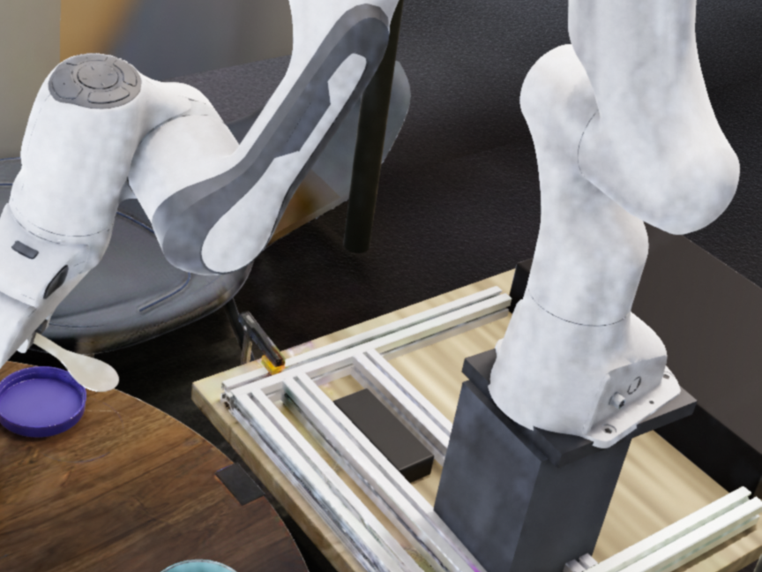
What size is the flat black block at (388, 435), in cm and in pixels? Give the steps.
True size ≈ 15.4 cm
Edge pixels: (348, 395), (427, 474)
Apparent size = sqrt((427 - 348)^2 + (474 - 395)^2) = 112 px
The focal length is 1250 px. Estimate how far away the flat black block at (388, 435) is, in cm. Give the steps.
Depth = focal length * true size / apparent size = 1250 * 15.4 / 112 = 171.9 cm
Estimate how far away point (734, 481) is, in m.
1.660
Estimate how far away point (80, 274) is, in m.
1.148
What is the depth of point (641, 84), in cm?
110.7
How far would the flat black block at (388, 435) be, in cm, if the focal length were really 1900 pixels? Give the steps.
Depth = focal length * true size / apparent size = 1900 * 15.4 / 112 = 261.2 cm
